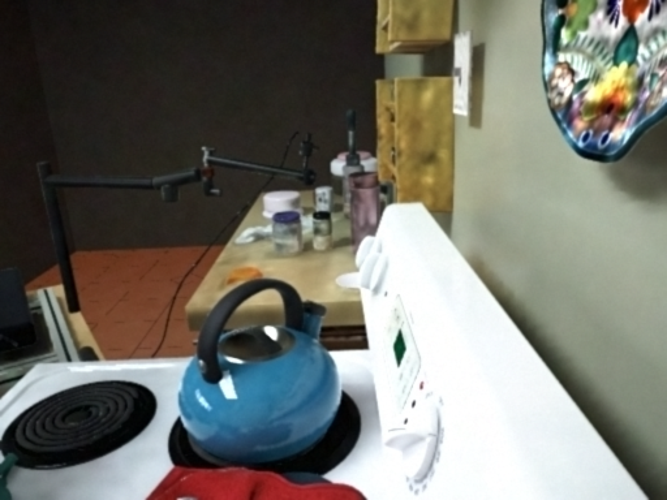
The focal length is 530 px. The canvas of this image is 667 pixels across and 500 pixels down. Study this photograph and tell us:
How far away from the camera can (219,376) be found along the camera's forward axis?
0.594m

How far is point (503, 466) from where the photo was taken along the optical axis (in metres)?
0.261

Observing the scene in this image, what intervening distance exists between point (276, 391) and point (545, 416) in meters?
0.355

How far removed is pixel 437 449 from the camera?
0.343m

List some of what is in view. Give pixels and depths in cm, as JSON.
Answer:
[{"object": "blue kettle", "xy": [228, 416], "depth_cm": 57.8}, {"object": "kettle lid", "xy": [263, 343], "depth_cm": 63.1}, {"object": "stove knob", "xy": [413, 449], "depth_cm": 35.5}]

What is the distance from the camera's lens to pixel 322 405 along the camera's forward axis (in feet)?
2.006

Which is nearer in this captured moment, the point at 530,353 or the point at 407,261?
the point at 530,353

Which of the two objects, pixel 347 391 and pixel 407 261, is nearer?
pixel 407 261

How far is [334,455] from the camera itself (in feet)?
2.046

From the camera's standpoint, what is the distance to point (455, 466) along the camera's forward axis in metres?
0.310

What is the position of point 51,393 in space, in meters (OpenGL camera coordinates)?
(-0.421, -0.215, -0.788)

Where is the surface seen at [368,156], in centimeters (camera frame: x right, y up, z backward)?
(13.3, 35.9, -203.7)

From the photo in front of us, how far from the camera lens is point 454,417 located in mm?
333

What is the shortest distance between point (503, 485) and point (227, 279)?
1.010m

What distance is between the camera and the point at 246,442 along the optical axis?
578 mm

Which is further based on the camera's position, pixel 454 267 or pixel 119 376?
pixel 119 376

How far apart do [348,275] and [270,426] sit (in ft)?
2.062

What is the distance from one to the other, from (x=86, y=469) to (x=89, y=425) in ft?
0.259
